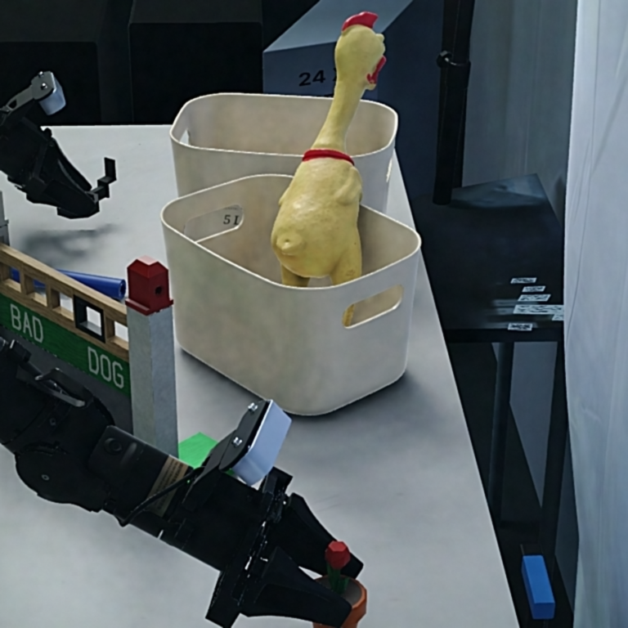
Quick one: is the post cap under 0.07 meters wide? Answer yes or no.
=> Yes.
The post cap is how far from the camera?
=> 1.26 meters.
